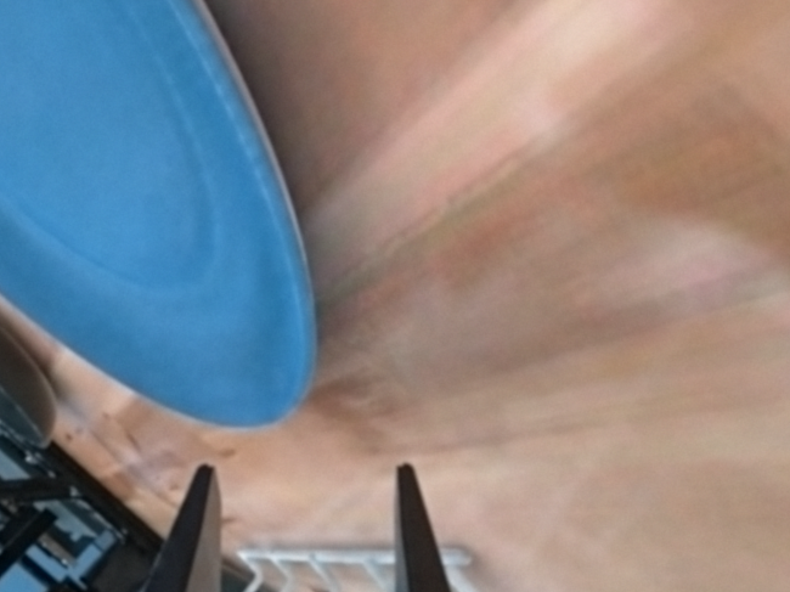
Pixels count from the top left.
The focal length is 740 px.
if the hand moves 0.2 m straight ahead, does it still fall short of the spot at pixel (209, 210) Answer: No
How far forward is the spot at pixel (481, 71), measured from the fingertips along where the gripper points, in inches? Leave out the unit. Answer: 1.3
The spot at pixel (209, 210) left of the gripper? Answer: Yes
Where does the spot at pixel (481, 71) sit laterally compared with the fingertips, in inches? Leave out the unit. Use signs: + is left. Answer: -1.2
